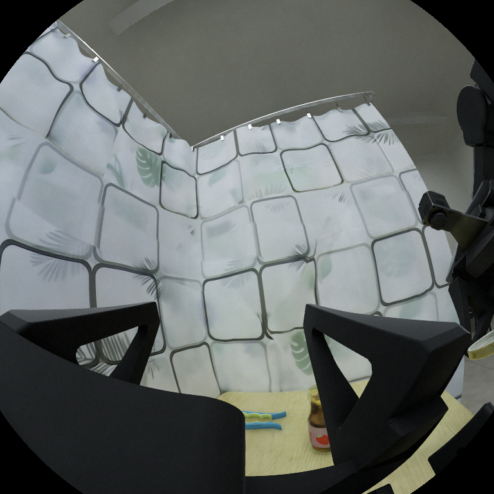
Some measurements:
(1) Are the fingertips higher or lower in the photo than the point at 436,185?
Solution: lower
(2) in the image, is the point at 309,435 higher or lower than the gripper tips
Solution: lower
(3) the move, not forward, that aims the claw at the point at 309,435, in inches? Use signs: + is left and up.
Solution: [-4.4, -11.3]
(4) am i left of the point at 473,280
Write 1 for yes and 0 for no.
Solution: 1
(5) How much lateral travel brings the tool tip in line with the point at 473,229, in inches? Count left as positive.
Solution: -8.8
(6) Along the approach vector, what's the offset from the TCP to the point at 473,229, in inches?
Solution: 0.6
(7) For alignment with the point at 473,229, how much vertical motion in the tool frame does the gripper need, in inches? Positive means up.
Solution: 2.0
